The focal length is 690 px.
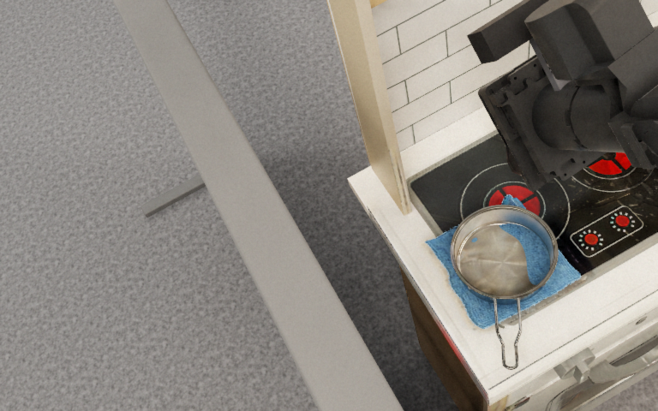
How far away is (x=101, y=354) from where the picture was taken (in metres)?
1.442

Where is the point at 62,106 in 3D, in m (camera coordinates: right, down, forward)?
(-0.707, -0.262, 1.831)

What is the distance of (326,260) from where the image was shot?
1448 mm

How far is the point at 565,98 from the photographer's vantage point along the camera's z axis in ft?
1.688

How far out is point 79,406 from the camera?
4.571 feet

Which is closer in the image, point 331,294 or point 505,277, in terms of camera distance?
point 331,294

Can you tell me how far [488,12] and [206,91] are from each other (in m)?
0.290

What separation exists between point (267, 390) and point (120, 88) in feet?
3.052

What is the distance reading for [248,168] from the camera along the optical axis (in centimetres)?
51.1

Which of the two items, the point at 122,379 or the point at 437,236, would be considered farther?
the point at 122,379

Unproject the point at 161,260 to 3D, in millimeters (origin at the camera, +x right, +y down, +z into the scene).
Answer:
(-370, 122, 1528)

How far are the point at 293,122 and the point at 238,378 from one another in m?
0.622

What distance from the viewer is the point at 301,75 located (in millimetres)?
1720

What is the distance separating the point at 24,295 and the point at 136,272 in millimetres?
267

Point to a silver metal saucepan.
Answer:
(498, 273)

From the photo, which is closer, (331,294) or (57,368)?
(331,294)

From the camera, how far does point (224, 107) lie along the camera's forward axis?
1.789ft

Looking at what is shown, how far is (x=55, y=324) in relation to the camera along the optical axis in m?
1.499
